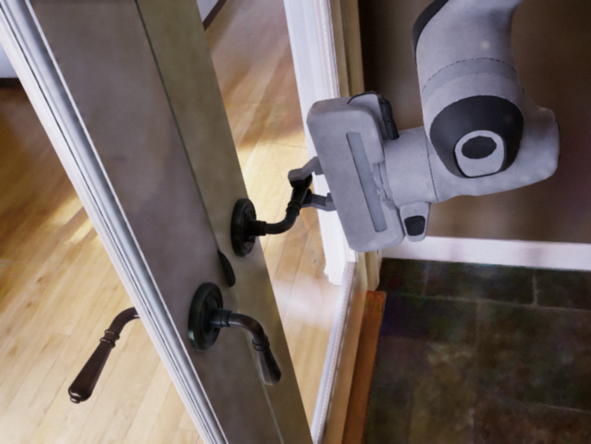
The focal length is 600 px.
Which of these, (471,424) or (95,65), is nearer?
(95,65)

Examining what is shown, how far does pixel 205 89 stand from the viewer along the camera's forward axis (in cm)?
57.8

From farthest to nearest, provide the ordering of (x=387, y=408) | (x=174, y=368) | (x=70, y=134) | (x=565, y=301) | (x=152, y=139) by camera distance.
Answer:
(x=565, y=301)
(x=387, y=408)
(x=174, y=368)
(x=152, y=139)
(x=70, y=134)

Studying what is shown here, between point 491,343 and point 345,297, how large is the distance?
45.5 cm

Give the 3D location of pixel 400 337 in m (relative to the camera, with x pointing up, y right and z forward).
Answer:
(-0.320, 0.292, 1.675)

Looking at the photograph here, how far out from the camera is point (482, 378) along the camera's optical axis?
60.82 inches

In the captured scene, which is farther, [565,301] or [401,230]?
[565,301]

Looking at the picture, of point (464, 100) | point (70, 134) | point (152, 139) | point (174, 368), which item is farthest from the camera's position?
point (174, 368)

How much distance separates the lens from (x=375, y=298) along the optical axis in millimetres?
1750

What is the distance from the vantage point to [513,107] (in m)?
0.548

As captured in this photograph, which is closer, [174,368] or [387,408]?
[174,368]

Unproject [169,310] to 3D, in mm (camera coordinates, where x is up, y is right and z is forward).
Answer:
(-78, -112, 535)

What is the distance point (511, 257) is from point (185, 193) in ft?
4.702

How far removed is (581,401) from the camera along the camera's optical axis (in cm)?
146.3

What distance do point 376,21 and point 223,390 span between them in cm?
99.7

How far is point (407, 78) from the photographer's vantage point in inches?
57.54

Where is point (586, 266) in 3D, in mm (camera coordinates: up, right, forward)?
(-127, 837, 1730)

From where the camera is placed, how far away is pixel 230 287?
66.6cm

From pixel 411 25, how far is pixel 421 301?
2.585 ft

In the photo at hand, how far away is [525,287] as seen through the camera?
1.738 meters

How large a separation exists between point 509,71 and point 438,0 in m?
0.112

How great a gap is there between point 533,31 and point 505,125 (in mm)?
895

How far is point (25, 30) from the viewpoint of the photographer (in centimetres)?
35.2
